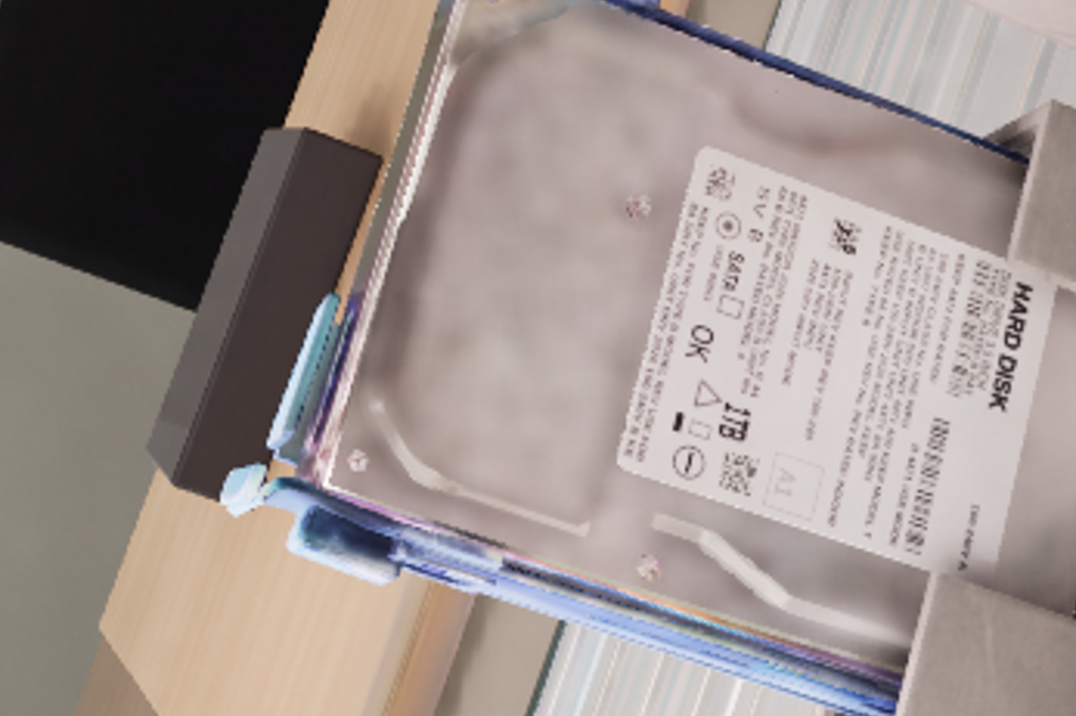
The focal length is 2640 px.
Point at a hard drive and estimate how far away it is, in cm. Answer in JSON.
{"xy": [612, 404], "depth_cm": 46.1}
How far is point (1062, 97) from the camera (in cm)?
60.9
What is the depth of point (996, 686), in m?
0.47
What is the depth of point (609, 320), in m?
0.46
